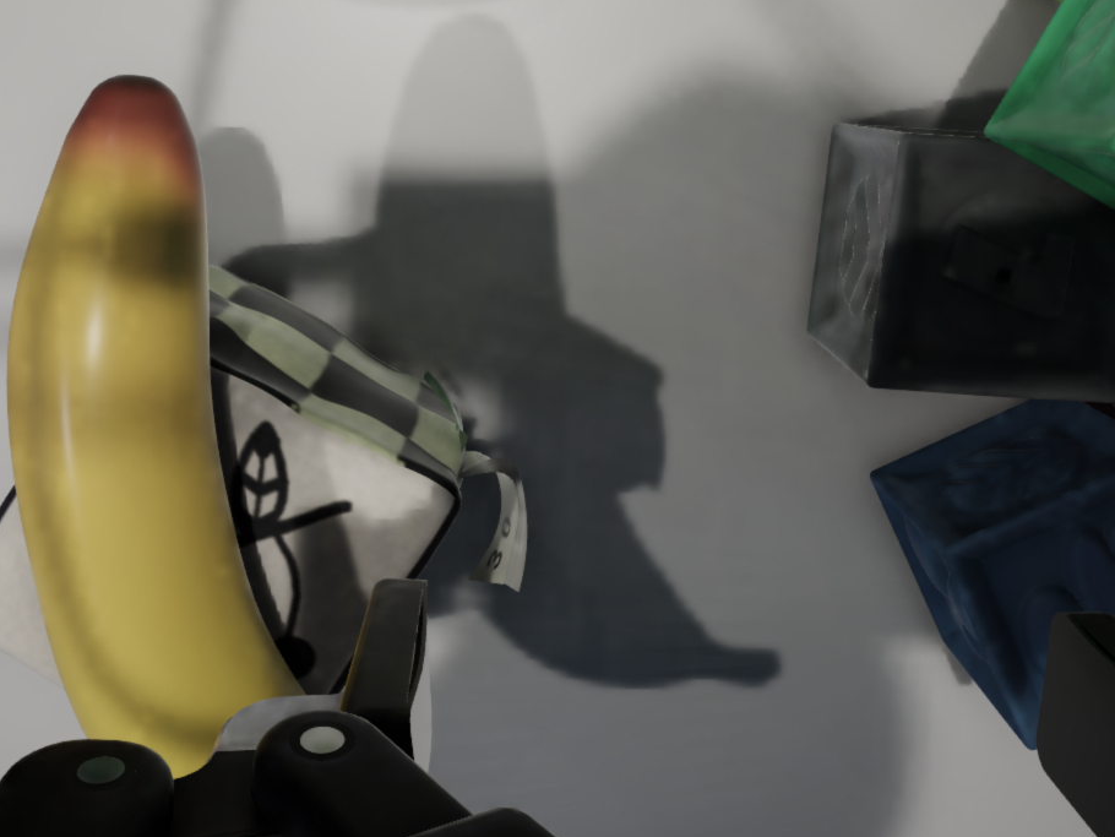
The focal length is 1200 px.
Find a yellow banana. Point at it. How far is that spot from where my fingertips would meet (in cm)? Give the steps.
Where the fingertips would meet: pixel (718, 623), depth: about 16.5 cm
Yellow banana: pixel (118, 554), depth: about 20.7 cm
Forward = object depth - fingertip depth = 20.7 - 16.5 = 4.2 cm
Right of the fingertips: about -9.6 cm
Down from the fingertips: about -0.1 cm
Total distance = sqrt(forward^2 + right^2 + down^2) = sqrt(4.2^2 + (-9.6)^2 + (-0.1)^2) = 10.5 cm
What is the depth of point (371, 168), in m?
0.300
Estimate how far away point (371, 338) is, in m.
0.308
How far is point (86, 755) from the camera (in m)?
0.104
